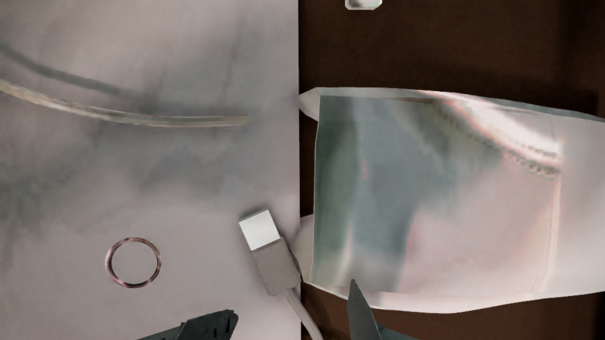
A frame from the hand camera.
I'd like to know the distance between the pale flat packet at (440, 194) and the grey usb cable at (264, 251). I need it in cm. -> 7.2 cm
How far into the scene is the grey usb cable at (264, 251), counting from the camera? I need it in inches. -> 7.7 in
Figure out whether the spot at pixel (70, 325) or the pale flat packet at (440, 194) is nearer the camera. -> the pale flat packet at (440, 194)
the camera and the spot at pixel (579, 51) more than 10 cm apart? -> yes
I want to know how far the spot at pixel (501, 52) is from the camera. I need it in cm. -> 22.5 cm
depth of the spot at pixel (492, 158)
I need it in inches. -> 6.4 in
